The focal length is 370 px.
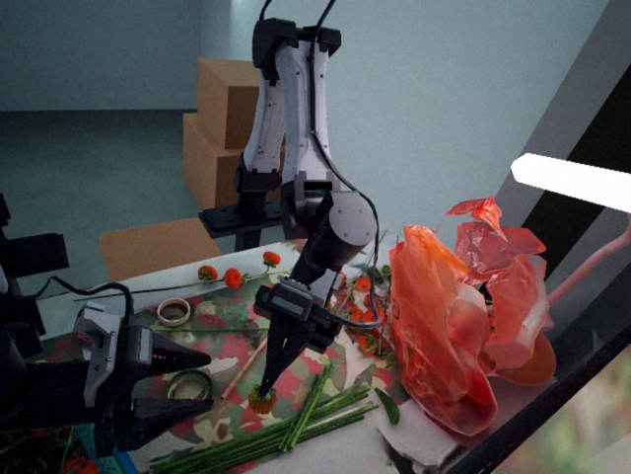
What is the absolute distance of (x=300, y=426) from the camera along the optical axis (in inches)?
19.68

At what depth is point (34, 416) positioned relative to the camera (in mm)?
312

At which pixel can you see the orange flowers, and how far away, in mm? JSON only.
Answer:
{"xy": [357, 317], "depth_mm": 623}

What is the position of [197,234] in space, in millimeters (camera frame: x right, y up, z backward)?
(-389, 8, -1225)

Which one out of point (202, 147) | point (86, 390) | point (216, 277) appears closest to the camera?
point (86, 390)

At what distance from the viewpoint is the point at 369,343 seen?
1.988ft

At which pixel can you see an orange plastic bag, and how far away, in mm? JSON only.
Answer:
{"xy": [444, 357], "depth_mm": 514}

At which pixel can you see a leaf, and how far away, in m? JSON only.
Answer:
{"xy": [394, 410], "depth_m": 0.538}

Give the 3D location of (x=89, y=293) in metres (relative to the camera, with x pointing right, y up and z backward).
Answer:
(-0.264, -0.066, -0.432)

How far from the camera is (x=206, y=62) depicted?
1.789 metres

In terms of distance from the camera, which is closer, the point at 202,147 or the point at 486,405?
the point at 486,405

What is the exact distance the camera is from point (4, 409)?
305mm

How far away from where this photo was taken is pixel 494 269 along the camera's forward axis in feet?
2.001

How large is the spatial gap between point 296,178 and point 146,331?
0.250 meters

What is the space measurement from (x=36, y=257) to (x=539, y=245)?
0.818m

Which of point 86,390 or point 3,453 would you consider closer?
point 86,390

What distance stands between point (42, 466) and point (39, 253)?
14.18 inches

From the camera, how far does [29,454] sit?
38.9cm

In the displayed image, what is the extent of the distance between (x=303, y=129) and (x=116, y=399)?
358 mm

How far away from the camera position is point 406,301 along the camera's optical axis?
0.557 metres
